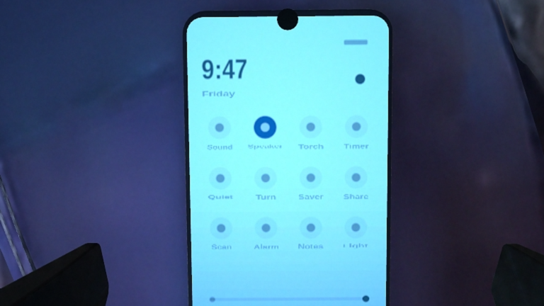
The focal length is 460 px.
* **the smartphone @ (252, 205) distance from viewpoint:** 6.2 in
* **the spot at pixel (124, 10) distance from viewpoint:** 6.3 in
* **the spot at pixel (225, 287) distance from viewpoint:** 6.3 in
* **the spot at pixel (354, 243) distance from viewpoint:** 6.2 in
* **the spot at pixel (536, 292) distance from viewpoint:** 3.5 in
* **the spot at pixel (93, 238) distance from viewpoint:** 6.6 in
